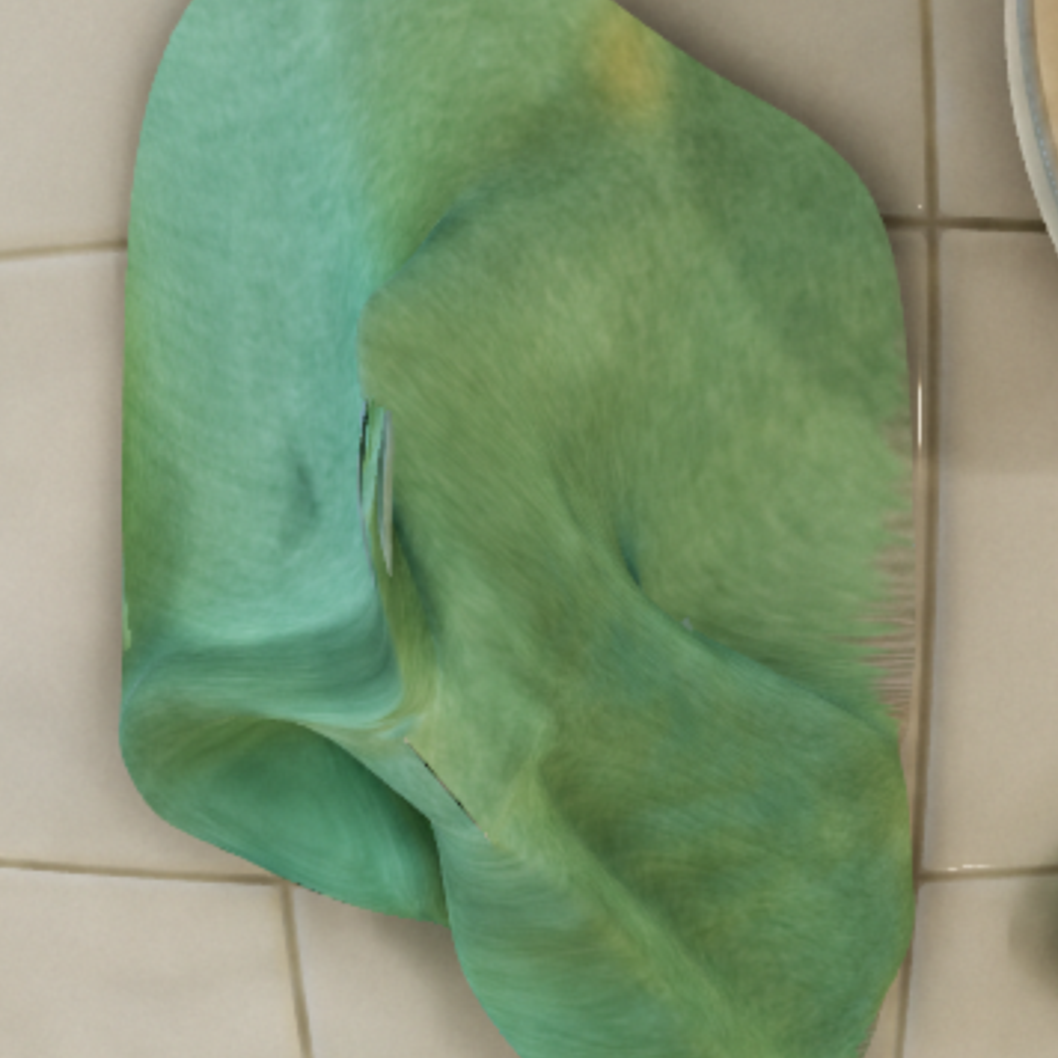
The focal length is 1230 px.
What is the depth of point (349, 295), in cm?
16.6
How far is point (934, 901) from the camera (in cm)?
20.8
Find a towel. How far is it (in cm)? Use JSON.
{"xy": [506, 364], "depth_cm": 16.8}
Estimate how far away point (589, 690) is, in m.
0.184
